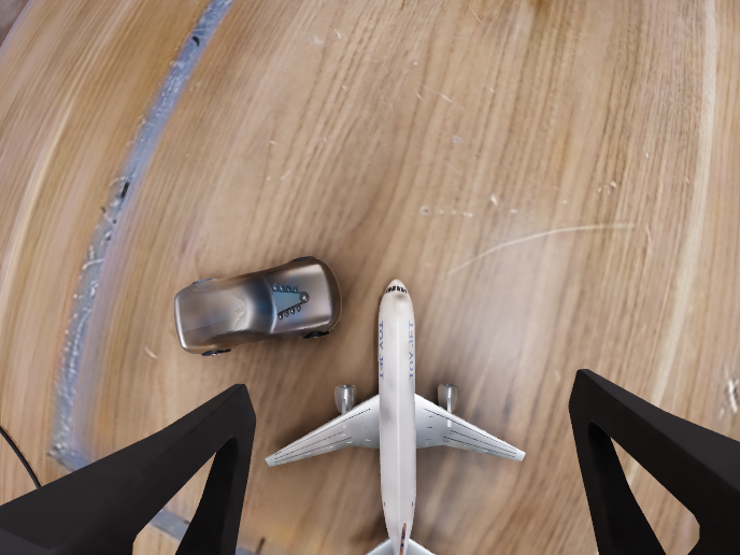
Which one is more in the foreground, the toy plane at (398,425) or the surface at (188,212)?
the toy plane at (398,425)

Give the 3D distance separating the metallic grey gadget at (254,309) and the toy plane at (398,425).
It's about 8.8 centimeters.

Estimate the distance that separates the surface at (726,133) and the surface at (668,546).
Roughly 27.8 centimeters.

Straight-line distance, the surface at (430,398) to the surface at (188,212)?
It's about 17.3 centimeters.

As seen in the photo, which lies farther from the camera: the surface at (71,25) or the metallic grey gadget at (254,309)?
That would be the surface at (71,25).

Find the distance between the surface at (668,546) and the camera.
I'd estimate 19.1 centimeters.

Is the surface at (323,270) more than 9.4 centimeters from where the picture was taken?
Yes

What's the range from the camera to the surface at (281,159)?
24.1 centimeters or so.

